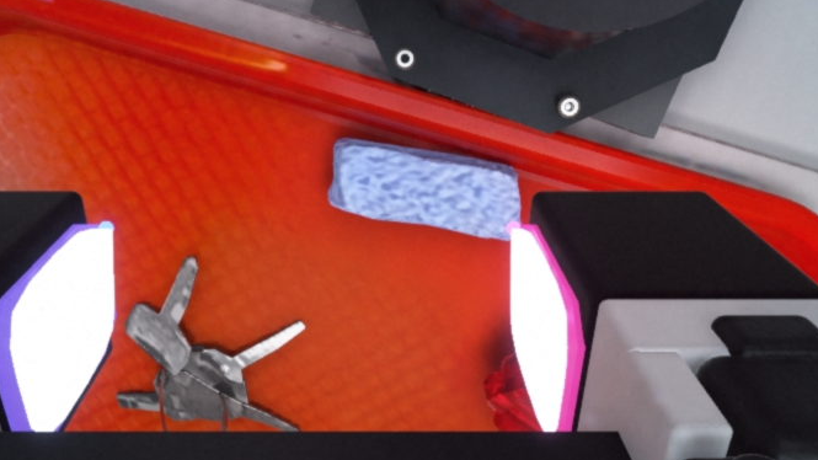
If we only count the gripper's forward direction, how far is the silver metallic trinket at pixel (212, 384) from the fingertips?
Answer: Roughly 134 mm.
If we only count the gripper's forward direction, how far is the blue sponge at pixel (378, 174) from the fingertips?
Answer: Roughly 136 mm.
If we only count the gripper's forward direction, how far is the spot at pixel (178, 288) from the fingertips?
Answer: Roughly 145 mm.
If we only count the gripper's forward direction, how far is the spot at pixel (781, 39) from the fingertips?
Answer: Roughly 159 mm.
